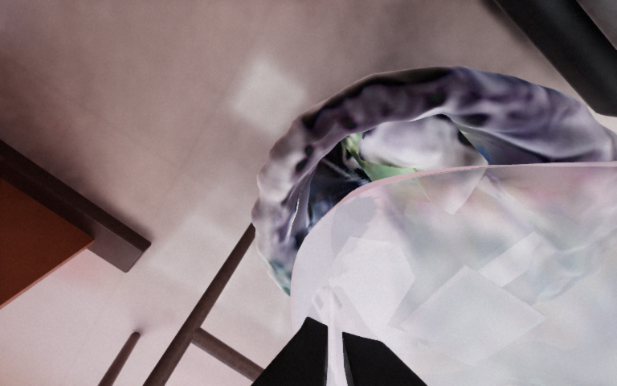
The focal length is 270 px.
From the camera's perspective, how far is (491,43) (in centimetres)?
36.9

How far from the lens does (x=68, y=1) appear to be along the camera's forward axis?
0.374 meters

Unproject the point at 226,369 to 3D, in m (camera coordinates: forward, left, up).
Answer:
(0.653, 0.199, -0.427)

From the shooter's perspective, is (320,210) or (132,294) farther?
(132,294)

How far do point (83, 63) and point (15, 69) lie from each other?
0.110m

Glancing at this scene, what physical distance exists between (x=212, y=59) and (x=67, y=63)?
0.223 meters

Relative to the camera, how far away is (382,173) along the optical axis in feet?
0.955

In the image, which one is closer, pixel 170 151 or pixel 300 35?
pixel 300 35

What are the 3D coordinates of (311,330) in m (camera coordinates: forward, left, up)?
(0.074, -0.001, -0.038)

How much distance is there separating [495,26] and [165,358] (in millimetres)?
571

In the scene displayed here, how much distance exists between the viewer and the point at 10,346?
659 millimetres

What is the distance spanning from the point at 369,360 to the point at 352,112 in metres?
0.152

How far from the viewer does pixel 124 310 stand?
59.5 centimetres

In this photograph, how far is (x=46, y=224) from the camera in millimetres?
446

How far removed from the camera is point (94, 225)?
0.475 m

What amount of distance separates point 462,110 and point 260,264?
0.447 metres

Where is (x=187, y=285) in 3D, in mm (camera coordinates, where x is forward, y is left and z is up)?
(558, 250, -190)

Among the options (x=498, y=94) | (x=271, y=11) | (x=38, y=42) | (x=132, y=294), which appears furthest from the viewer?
(x=132, y=294)

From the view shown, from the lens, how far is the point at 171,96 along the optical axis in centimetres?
41.6

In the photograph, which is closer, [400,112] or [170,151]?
[400,112]

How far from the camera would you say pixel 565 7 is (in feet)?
0.867

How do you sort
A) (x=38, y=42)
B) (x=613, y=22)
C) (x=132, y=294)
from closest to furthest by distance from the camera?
(x=613, y=22), (x=38, y=42), (x=132, y=294)

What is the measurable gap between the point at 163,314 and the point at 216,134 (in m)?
0.428
